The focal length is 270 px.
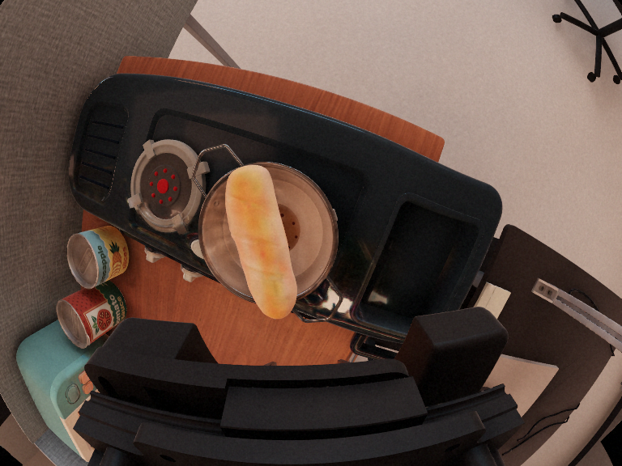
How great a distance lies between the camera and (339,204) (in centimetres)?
20.0

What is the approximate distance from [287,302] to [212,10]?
1.310m

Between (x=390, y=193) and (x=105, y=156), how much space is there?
27.7 cm

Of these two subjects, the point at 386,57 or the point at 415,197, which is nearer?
the point at 415,197

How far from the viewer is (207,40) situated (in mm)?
391

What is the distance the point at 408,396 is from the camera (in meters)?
0.032

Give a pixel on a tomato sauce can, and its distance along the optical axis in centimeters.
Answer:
(91,308), 22.9 centimeters

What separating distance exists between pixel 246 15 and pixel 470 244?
3.922ft

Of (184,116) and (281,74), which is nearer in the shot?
(184,116)

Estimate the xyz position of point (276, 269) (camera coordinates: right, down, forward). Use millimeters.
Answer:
(-20, 22, 156)

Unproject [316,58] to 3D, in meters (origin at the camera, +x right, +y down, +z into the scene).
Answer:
(0.020, -0.659, 0.856)

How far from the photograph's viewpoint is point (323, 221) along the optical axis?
18.4 centimetres

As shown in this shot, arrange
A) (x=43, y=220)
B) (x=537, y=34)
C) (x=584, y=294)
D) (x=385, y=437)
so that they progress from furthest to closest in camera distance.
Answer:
1. (x=537, y=34)
2. (x=584, y=294)
3. (x=43, y=220)
4. (x=385, y=437)

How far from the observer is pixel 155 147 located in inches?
7.80

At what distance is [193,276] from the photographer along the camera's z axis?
9.15 inches

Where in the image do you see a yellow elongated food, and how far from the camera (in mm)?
[280, 292], 157 mm

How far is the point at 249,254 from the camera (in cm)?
15.4

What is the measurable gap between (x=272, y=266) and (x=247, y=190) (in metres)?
0.047

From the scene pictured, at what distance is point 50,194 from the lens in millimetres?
212
